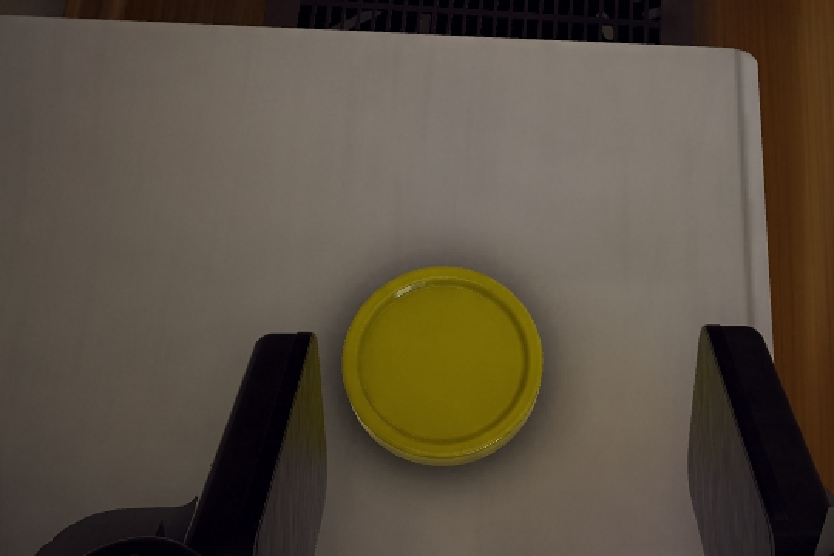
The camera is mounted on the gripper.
Input: Looking at this photo, what's the depth of the yellow disc?
Options: 0.346 m | 0.182 m
Output: 0.182 m
Input: Let's figure out how wide the yellow disc is.
Options: 0.032 m | 0.057 m
Output: 0.032 m
